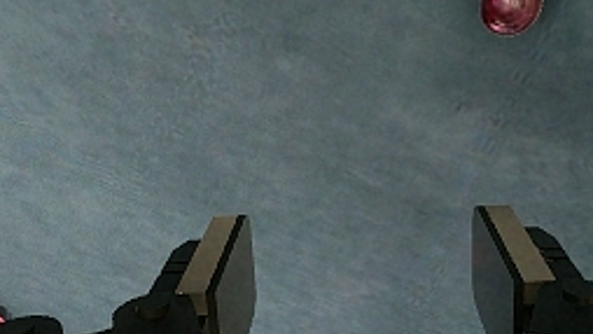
> How far into the scene is the spot at (454, 26), counting from the camera in millimetres?
228
> How far into the scene is the spot at (110, 96), counting from the camera in millimetres?
287
> How far into the scene is the spot at (500, 202), counting from the camera in millimetres?
267
> How far into the scene is the spot at (283, 244), counting from the camera in millimetres?
313
> How far into the scene is the spot at (1, 199), counting from the camera in millimetres?
347
